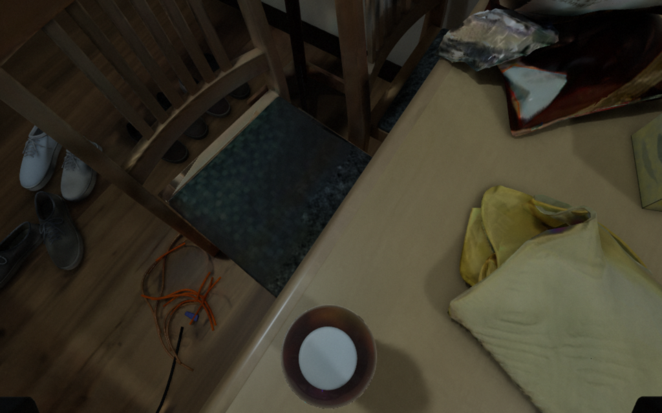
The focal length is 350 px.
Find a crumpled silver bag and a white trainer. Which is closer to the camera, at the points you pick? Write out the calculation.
Crumpled silver bag: pixel (511, 31), depth ≈ 44.2 cm
White trainer: pixel (42, 151), depth ≈ 128.9 cm
Comparison: 44.2 < 128.9
Answer: crumpled silver bag
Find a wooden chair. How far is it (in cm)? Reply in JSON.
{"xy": [249, 169], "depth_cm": 78.2}
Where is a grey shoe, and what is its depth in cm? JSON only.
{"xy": [59, 219], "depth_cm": 119.9}
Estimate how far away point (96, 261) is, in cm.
119.9
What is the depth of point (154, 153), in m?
0.740
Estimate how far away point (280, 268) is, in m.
0.702
